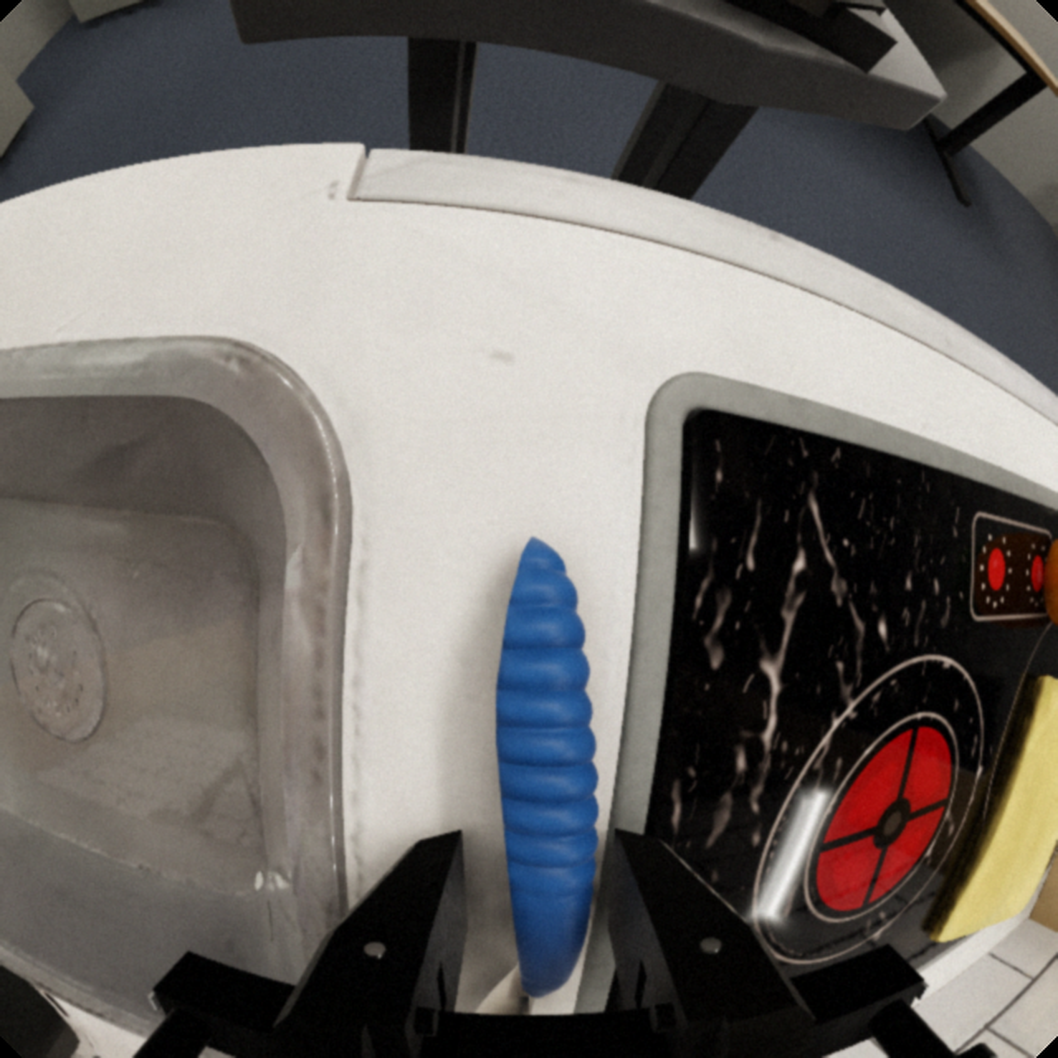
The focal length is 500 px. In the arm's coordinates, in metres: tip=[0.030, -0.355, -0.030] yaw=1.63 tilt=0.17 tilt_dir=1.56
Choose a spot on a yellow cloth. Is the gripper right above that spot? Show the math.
Yellow cloth: at (1020, 800)
Spot straight below the gripper: (534, 871)
Offset right in the image ≈ 0.179 m
Offset up in the image ≈ -0.031 m (measured parallel to the ground, though from here the point appears above the landing spot)
Image right, in the arm's axes = (cos(yaw), sin(yaw)) = (cos(1.63), sin(1.63)) = (-0.059, 0.998)
Image up, in the arm's axes = (-sin(yaw), cos(yaw)) = (-0.998, -0.059)
Move = offset right * image right + offset up * image up = 0.179 * (-0.059, 0.998) + (-0.031) * (-0.998, -0.059) = (0.020, 0.180) m
Target = tip + move = (0.030, -0.355) + (0.020, 0.180) = (0.050, -0.175) m
Distance to move = sqrt(0.020^2 + 0.180^2) = 0.181 m
Lined up (within 0.02 m)? 0.181 >= 0.02, so no
